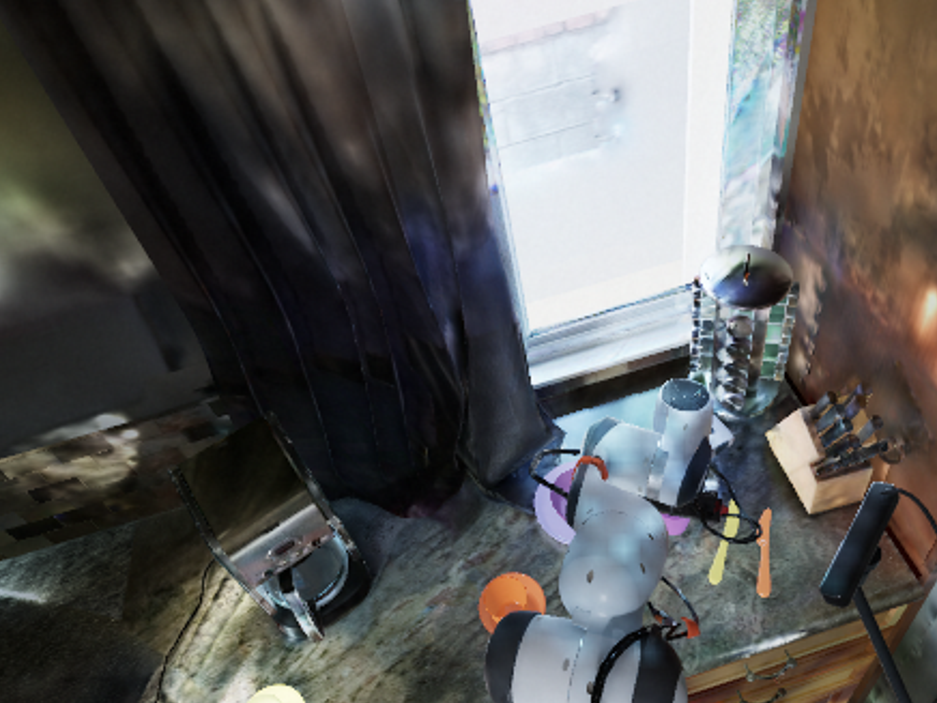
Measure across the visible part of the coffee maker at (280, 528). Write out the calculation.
True span: about 19.0 cm
Endpoints: (221, 565), (326, 500)
Span in the image = sqrt((326 - 221)^2 + (565 - 500)^2) = 123 px
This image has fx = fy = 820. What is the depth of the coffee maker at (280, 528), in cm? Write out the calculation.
Distance = focal length * true span / span in the image = 820 * 19.0 / 123 = 126.7 cm
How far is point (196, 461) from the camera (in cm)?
136.3
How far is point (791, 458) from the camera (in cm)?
153.4
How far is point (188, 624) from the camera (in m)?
1.572
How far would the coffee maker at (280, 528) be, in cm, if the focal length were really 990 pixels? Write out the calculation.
Distance = focal length * true span / span in the image = 990 * 19.0 / 123 = 152.9 cm
